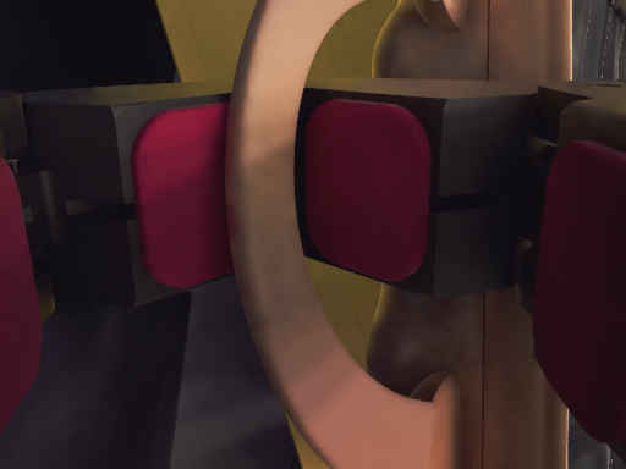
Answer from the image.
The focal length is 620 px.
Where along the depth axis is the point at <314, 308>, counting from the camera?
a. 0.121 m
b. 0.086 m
a. 0.121 m
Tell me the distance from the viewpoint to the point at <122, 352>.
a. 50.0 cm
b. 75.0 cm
b. 75.0 cm
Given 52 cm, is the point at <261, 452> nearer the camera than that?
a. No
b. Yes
a. No
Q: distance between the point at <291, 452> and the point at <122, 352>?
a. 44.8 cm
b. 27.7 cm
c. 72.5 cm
a. 44.8 cm
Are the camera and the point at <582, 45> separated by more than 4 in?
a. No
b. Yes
b. Yes
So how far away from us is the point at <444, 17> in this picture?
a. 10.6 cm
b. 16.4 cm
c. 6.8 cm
b. 16.4 cm
